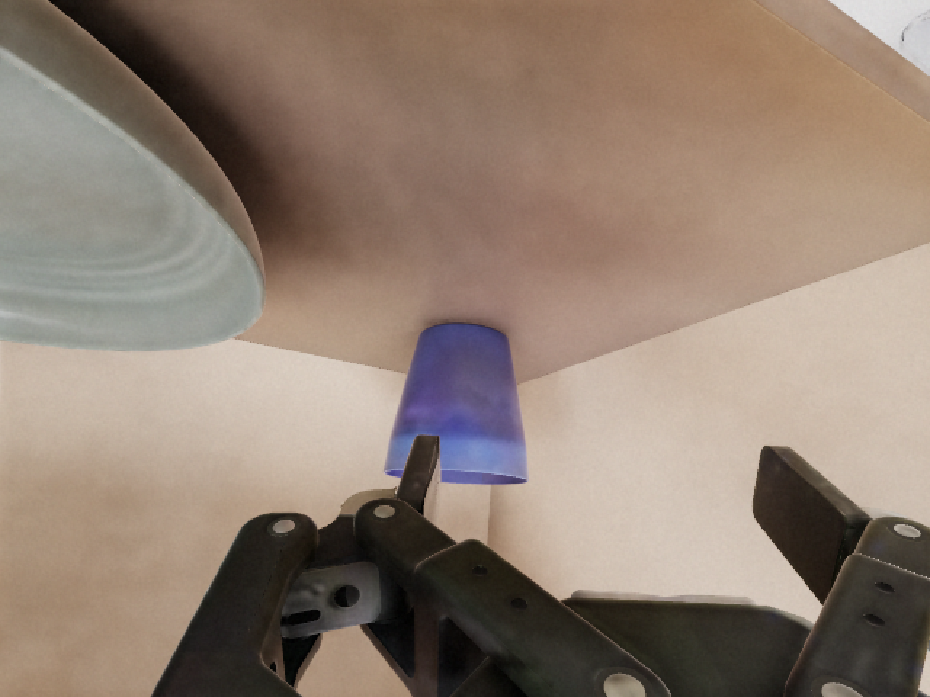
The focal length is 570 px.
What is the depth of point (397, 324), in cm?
31.9
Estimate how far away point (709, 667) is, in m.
0.080
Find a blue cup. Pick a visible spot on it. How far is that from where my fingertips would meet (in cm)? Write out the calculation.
Where the fingertips would meet: pixel (588, 450), depth ≈ 16.9 cm
Blue cup: pixel (465, 404), depth ≈ 27.9 cm
Ahead = object depth − fingertip depth = 27.9 − 16.9 = 11.0 cm
Right of the fingertips ≈ -3.6 cm
Down from the fingertips ≈ -0.3 cm
Distance = √(ahead² + right² + down²) = √(11.0² + (-3.6)² + (-0.3)²) = 11.6 cm
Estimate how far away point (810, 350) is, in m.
0.228
